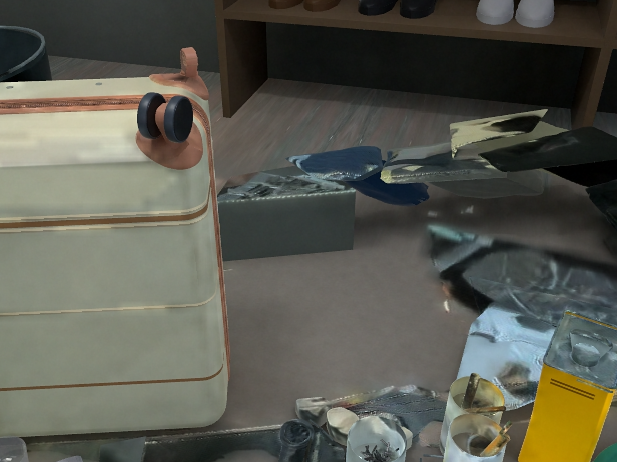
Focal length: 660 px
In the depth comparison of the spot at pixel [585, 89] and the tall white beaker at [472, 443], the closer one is the tall white beaker at [472, 443].
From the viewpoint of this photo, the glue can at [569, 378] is 33.9 inches away.
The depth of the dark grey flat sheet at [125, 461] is 38.3 inches.
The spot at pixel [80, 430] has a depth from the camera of 39.0 inches.
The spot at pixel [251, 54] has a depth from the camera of 82.3 inches.
